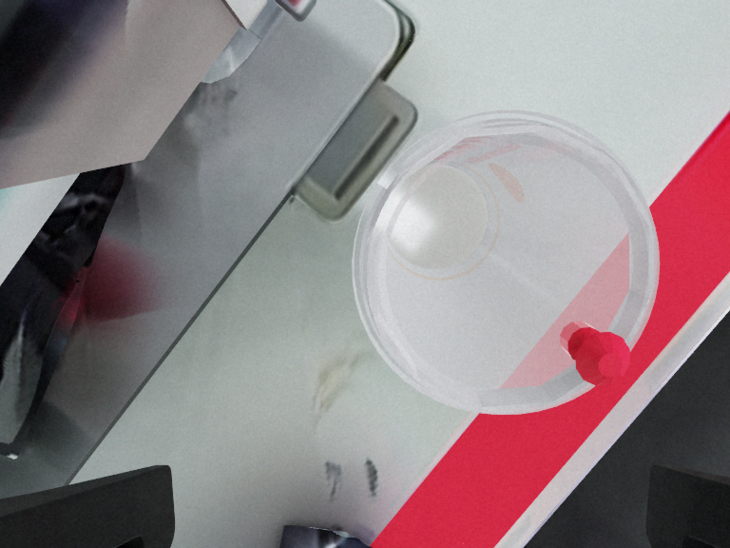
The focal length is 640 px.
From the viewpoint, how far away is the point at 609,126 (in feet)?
1.116

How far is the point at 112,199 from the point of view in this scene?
1.131 ft

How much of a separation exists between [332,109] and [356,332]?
12.2cm

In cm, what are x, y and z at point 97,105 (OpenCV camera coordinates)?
(-7.0, -4.4, 17.0)

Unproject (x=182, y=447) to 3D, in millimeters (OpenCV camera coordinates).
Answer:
(-104, 99, 370)

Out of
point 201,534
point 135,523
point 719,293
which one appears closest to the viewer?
point 135,523

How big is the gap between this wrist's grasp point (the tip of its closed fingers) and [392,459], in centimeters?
26.0

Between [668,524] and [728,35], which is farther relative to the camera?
[728,35]

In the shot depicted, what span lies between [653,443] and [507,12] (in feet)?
3.456

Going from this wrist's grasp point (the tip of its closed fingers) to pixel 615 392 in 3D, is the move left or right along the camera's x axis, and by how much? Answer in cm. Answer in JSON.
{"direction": "right", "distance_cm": 13.7}

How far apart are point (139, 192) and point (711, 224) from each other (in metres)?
0.314

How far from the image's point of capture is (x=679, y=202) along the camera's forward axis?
34.7cm

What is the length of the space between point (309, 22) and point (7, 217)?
0.686 ft

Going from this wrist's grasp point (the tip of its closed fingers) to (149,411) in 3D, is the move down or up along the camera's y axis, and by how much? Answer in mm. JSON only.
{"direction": "down", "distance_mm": 36}

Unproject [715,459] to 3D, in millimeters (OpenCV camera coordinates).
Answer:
(656, 348, 1169)

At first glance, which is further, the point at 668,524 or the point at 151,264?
the point at 151,264

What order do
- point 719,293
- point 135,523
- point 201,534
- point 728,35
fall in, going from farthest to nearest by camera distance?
point 201,534
point 719,293
point 728,35
point 135,523

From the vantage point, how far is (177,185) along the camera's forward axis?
1.130 ft

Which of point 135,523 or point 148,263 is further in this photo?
point 148,263

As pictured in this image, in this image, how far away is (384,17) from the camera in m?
0.330

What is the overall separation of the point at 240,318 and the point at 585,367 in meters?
0.239

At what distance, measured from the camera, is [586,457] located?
0.372 metres

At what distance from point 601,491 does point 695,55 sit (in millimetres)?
1029

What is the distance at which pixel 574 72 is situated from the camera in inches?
13.21

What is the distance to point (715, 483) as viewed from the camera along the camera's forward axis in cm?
9.4

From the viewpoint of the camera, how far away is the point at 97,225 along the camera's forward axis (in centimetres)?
34.6

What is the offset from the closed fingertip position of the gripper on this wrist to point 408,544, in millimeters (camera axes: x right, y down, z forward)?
(17, 119, 260)
